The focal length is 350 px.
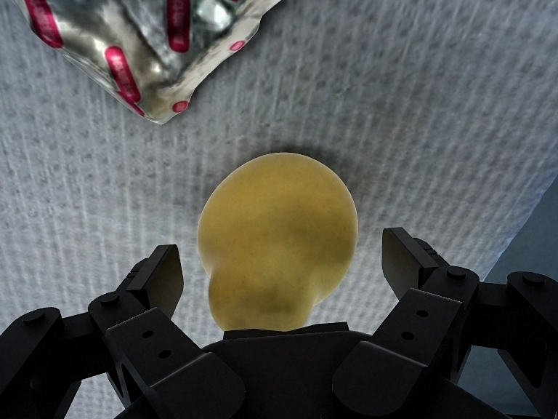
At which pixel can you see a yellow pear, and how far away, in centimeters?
(279,222), 13.4 centimeters

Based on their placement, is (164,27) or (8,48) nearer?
(164,27)

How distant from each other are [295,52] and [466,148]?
0.102m

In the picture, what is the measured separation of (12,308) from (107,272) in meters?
0.075

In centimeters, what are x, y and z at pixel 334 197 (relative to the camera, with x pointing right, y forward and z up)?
(2.3, 14.6, 0.5)

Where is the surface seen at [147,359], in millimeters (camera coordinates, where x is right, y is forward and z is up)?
(-27, 71, -30)

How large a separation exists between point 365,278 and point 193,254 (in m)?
0.113

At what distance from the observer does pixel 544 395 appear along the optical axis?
0.083m

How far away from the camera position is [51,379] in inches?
3.80

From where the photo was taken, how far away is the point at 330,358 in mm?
76

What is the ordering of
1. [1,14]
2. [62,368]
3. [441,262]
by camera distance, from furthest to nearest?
[1,14], [441,262], [62,368]

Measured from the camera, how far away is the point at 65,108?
0.536ft

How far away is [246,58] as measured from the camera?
155 millimetres

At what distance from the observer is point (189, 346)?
0.242 ft

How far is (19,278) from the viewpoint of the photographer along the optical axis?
0.220 meters

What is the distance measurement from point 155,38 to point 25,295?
0.637 ft

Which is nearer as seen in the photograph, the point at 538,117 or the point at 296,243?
the point at 296,243

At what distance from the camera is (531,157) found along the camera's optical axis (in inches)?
7.42
